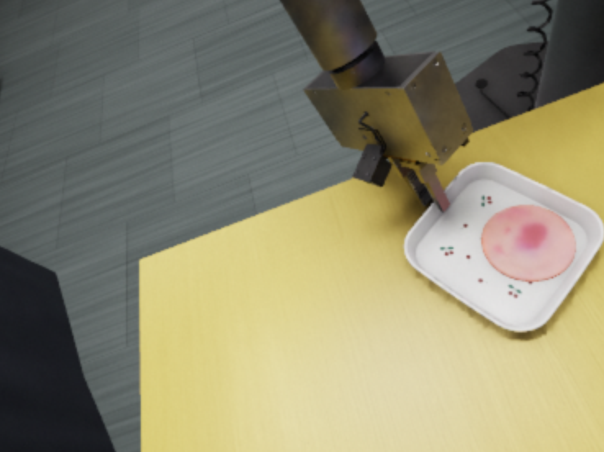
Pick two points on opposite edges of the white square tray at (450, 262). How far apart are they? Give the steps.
Actual span ≈ 14.6 cm
Opposite edges: (462, 302), (541, 183)
Span in the image = √((541 − 462)² + (302 − 183)²) = 143 px
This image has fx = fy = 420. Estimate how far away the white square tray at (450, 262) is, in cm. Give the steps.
Depth = focal length × actual span ÷ span in the image = 420 × 14.6 ÷ 143 = 42.9 cm
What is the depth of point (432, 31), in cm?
171.9
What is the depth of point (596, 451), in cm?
32.3
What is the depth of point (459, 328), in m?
0.392
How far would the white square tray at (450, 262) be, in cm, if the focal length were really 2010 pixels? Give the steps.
Depth = focal length × actual span ÷ span in the image = 2010 × 14.6 ÷ 143 = 205.2 cm
